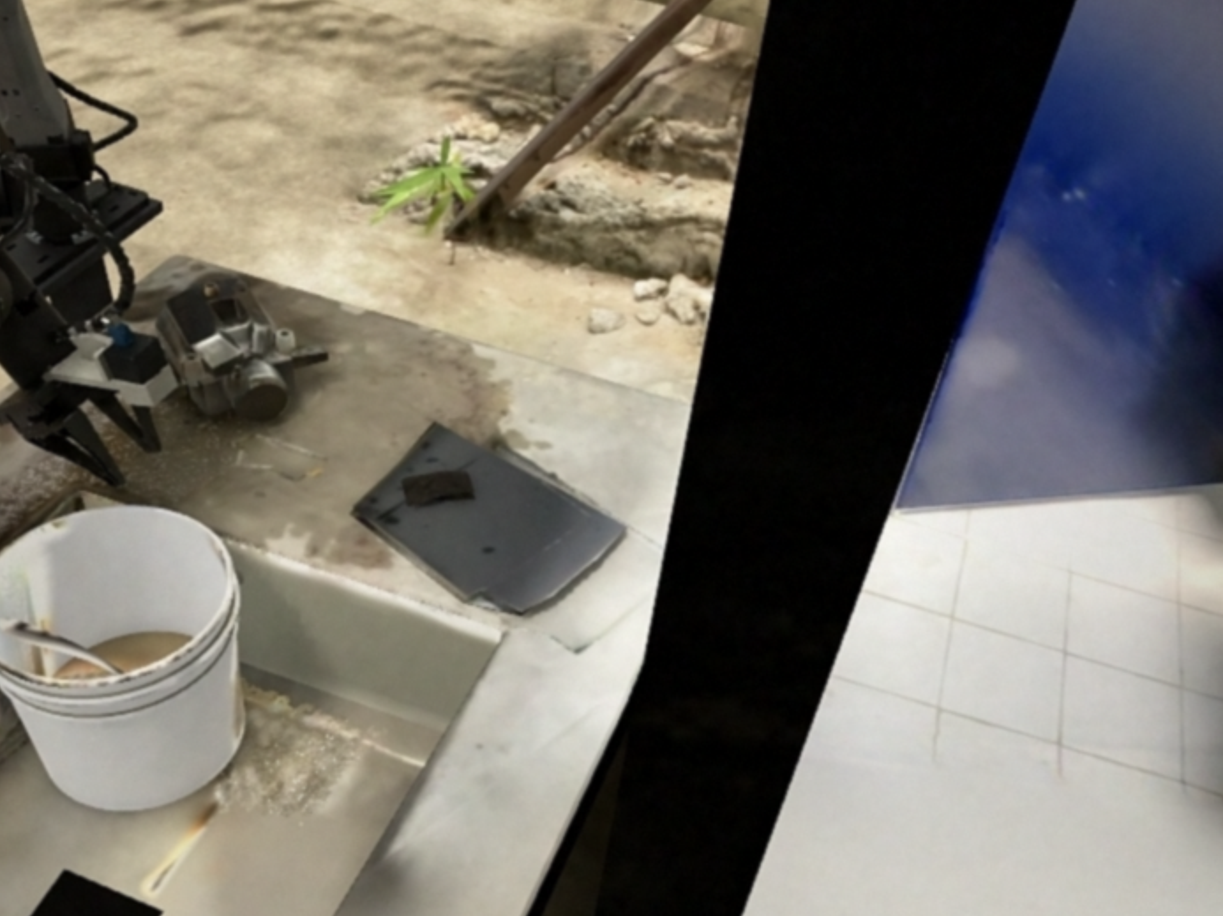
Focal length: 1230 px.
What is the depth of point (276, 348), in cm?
114.7
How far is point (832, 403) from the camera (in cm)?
71.1
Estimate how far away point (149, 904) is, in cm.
96.0
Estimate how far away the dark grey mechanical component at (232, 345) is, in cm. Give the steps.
Actual span ≈ 10.8 cm
Edge pixels: (190, 398), (264, 308)
Apparent span = sqrt((264 - 190)^2 + (398 - 308)^2) = 117 px
Distance = focal length * actual span / apparent span = 1230 * 10.8 / 117 = 113.5 cm
